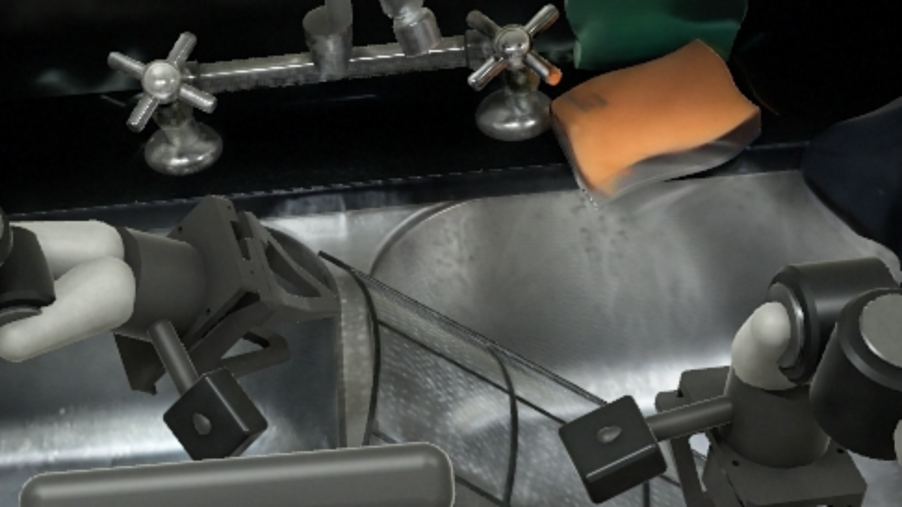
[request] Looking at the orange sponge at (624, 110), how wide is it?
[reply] Approx. 0.11 meters.
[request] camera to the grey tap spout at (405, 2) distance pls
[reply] Approx. 2.32 meters.
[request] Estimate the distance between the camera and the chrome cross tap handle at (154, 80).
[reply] Approx. 2.50 meters.
